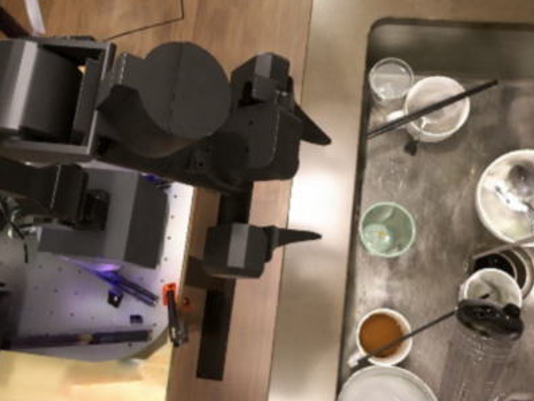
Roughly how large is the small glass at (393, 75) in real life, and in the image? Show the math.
True size ≈ 8.2 cm
Endpoints: (373, 96), (406, 63)
Apparent size = √((406 − 373)² + (96 − 63)²) = 47 px
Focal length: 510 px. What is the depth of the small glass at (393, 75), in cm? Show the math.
Depth = focal length × true size ÷ apparent size = 510 × 8.2 ÷ 47 = 89.0 cm
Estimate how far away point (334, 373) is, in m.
0.699
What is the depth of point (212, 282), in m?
1.418
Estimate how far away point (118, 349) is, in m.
0.919
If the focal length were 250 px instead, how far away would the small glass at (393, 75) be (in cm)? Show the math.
Depth = focal length × true size ÷ apparent size = 250 × 8.2 ÷ 47 = 43.6 cm
